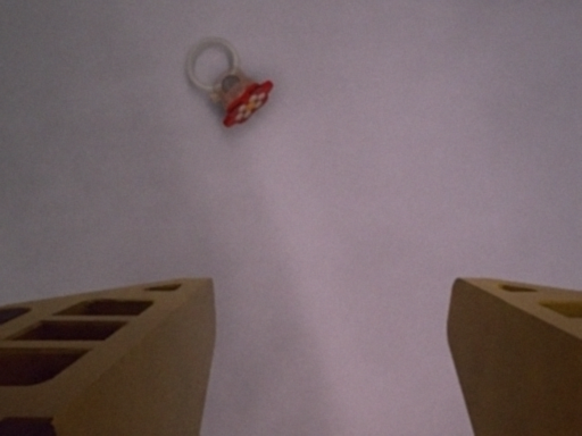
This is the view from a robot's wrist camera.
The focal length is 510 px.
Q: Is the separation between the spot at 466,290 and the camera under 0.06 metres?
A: No.
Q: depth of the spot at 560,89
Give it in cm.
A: 20.7 centimetres.
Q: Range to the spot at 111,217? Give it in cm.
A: 21.6 centimetres.
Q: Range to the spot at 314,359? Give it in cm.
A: 22.3 centimetres.
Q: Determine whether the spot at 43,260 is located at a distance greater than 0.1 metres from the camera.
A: Yes.
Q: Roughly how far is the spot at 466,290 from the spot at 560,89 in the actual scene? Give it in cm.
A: 15.3 centimetres.
